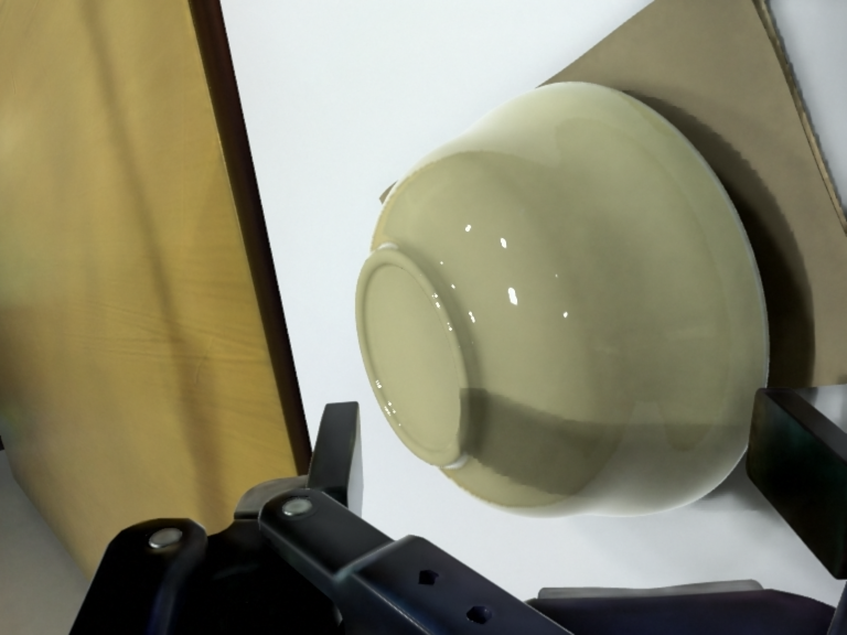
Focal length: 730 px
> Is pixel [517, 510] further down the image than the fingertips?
Yes
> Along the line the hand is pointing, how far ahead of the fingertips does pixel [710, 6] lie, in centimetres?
3.7 cm
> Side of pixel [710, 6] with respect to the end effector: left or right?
Right
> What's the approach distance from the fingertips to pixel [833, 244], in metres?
0.011 m
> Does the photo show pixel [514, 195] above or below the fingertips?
Above
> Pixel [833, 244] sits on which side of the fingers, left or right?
Right
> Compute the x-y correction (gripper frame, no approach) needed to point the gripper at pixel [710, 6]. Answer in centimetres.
Right 4.3 cm / up 9.0 cm
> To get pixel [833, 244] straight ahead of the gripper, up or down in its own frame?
Up
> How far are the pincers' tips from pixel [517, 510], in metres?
0.038 m
